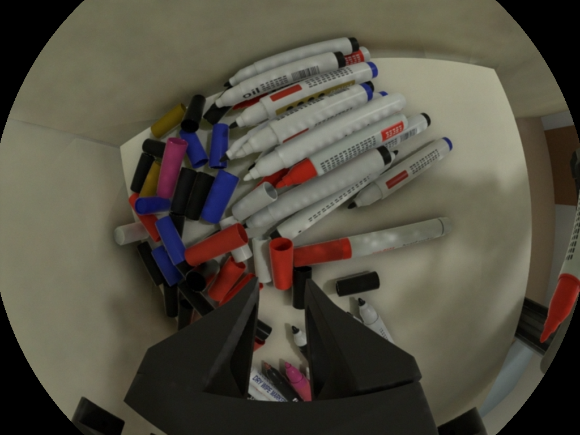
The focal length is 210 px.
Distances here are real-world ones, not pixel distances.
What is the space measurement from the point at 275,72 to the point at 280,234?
0.123 m

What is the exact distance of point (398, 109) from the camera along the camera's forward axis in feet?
0.446

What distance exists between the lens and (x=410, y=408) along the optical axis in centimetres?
2.5

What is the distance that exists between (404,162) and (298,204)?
0.101m

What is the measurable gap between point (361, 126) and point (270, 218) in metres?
0.098

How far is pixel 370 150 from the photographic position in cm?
14.0

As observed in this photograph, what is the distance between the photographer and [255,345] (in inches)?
6.42

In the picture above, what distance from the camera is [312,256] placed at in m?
0.157

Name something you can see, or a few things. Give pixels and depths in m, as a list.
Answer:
- white marker (409, 168): 0.151 m
- black cap (345, 289): 0.162 m

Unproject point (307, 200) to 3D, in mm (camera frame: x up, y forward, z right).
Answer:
(12, 149, 13)

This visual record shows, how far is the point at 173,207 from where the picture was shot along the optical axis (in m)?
0.153

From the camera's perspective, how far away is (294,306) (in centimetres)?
16.5

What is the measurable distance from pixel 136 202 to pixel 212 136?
0.267ft

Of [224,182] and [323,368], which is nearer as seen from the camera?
[323,368]

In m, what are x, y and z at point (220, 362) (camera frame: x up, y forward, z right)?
(-0.037, 0.042, -0.018)

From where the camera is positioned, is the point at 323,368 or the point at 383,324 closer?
the point at 323,368

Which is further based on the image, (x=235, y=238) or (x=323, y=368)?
(x=235, y=238)

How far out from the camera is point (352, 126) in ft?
0.441
